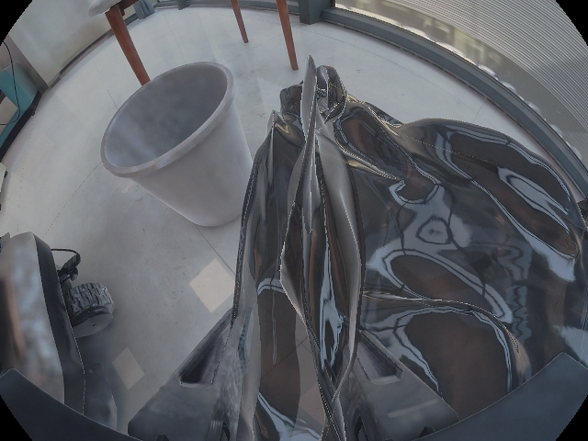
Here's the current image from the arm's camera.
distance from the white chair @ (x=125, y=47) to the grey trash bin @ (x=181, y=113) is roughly 22 centimetres
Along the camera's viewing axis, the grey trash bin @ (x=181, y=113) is 39 centimetres out.
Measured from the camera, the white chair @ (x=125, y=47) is 30 centimetres away.
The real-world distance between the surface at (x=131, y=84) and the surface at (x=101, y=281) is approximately 88 centimetres.
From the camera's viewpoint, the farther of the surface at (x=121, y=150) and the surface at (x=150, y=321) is the surface at (x=150, y=321).
